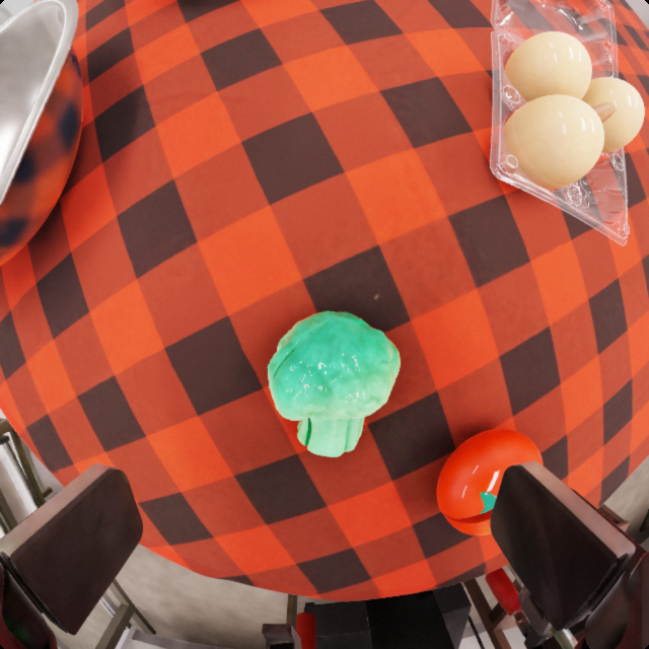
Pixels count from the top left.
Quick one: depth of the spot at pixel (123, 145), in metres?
0.136 m or so.
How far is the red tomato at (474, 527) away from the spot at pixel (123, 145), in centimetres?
approx 27.7 cm
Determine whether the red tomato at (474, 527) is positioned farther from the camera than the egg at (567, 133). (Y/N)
Y
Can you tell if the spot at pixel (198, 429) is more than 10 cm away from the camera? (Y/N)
Y
